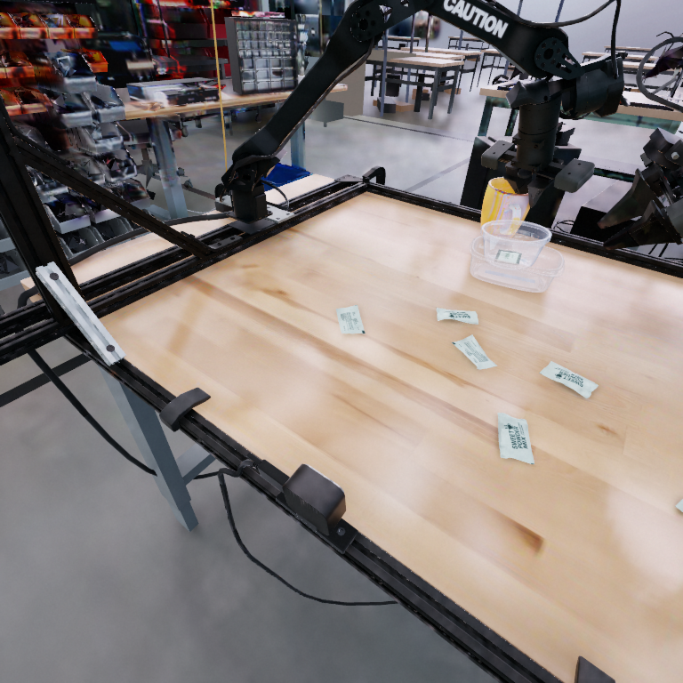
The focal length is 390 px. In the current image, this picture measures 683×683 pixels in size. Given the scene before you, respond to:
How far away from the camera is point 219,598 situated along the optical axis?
102.2 cm

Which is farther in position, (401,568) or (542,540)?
(542,540)

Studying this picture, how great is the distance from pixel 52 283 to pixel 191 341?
0.167m

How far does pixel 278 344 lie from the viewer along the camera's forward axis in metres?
0.525

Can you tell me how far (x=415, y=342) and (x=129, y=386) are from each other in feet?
1.208

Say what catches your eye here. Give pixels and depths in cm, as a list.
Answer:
- round clear plastic tub (502, 237): 68.9 cm
- white sweetener packet (349, 321): 56.4 cm
- rectangular clear plastic tub (549, 270): 61.0 cm

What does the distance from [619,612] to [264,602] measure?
955 mm

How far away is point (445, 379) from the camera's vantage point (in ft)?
1.592

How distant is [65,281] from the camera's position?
1.528 ft

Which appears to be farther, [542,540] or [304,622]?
[304,622]

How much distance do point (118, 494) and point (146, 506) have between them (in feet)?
0.354

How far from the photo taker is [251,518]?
1187mm

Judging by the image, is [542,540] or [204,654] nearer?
[542,540]

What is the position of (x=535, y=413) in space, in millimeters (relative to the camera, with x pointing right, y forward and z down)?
(222, 448, 82)

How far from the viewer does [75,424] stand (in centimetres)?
143.1

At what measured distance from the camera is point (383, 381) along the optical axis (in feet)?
1.568

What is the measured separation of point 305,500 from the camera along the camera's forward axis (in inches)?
11.98

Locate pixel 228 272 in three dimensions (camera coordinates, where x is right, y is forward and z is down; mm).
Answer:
(-192, 665, -117)
